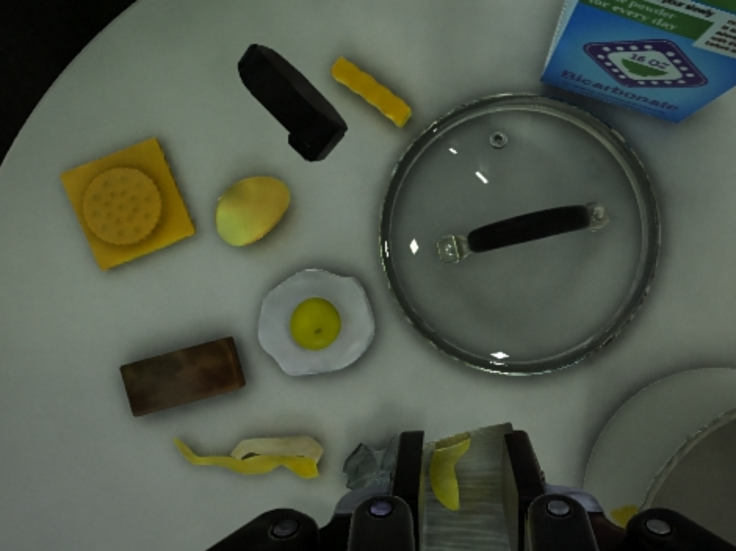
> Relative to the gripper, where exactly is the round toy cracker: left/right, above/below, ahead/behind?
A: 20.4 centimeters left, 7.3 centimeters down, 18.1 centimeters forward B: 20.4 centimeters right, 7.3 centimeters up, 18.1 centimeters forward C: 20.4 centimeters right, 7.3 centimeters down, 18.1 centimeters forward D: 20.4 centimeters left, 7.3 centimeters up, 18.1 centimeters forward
D
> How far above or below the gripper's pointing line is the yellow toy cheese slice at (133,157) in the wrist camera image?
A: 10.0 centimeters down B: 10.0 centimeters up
B
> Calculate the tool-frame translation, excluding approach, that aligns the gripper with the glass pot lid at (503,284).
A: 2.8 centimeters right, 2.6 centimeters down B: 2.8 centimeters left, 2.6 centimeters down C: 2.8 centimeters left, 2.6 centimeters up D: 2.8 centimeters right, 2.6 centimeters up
D
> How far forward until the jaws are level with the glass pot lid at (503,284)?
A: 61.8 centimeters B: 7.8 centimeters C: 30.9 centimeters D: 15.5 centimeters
D
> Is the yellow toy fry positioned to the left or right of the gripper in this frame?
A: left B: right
A
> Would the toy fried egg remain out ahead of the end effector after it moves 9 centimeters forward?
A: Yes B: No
A
